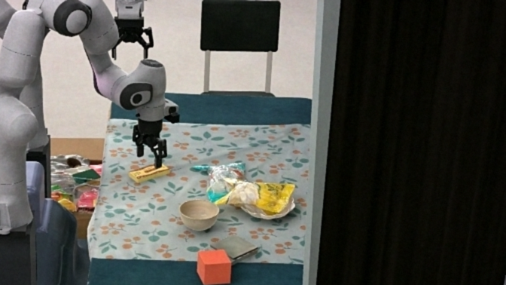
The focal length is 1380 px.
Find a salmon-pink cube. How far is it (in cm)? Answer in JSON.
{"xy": [208, 266], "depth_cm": 375.0}
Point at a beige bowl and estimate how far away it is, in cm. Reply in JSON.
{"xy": [193, 212], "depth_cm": 408.1}
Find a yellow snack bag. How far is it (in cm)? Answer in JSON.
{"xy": [275, 195], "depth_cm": 414.3}
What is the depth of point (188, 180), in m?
4.298
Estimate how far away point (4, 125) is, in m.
3.771
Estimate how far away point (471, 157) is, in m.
3.419
